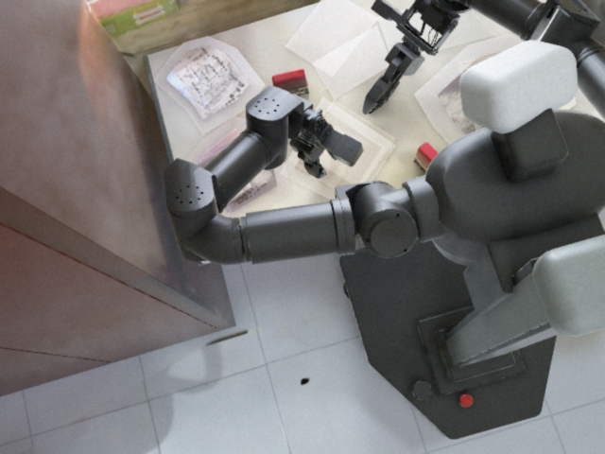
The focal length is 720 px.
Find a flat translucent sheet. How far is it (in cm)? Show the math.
Pixel: (371, 52)
Edge pixels: (323, 82), (384, 44)
Apparent span = √((384 - 323)² + (82 - 44)²) = 72 px
True span ≈ 17.1 cm
Depth = focal length × true span / apparent span = 720 × 17.1 / 72 = 171.0 cm
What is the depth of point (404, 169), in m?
1.624
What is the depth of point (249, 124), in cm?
129.5
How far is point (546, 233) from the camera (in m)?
1.112
